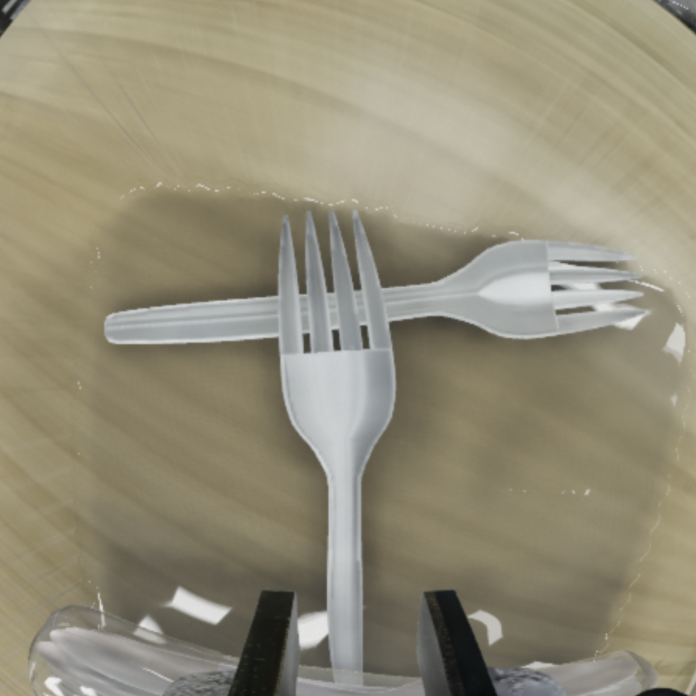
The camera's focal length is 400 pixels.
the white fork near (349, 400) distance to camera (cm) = 9.7
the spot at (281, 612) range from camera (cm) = 6.6
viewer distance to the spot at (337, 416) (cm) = 9.7
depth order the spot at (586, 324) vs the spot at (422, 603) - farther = spot at (586, 324)
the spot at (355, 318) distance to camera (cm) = 9.7
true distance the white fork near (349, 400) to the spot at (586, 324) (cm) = 6.9
